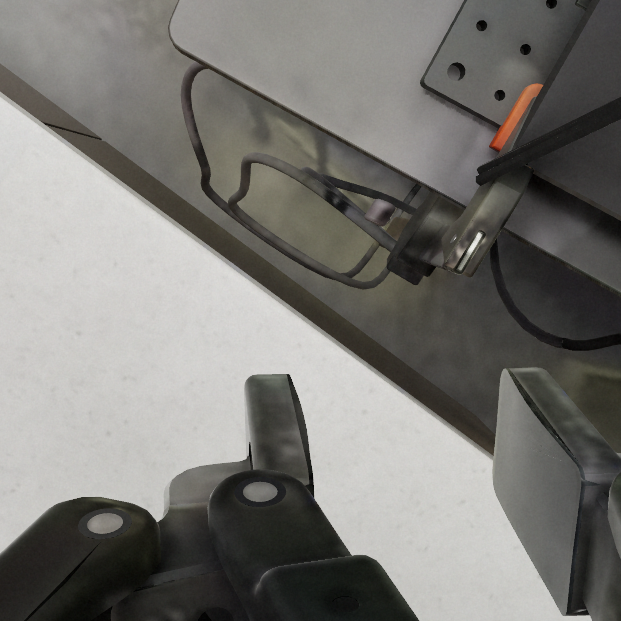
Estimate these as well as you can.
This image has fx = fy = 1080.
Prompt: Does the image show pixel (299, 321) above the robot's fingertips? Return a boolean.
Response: true

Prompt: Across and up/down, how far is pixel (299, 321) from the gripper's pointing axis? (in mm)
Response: 23mm right and 101mm down

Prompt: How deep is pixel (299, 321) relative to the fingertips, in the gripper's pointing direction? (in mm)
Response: 331mm

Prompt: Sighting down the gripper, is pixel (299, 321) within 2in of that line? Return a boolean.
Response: false

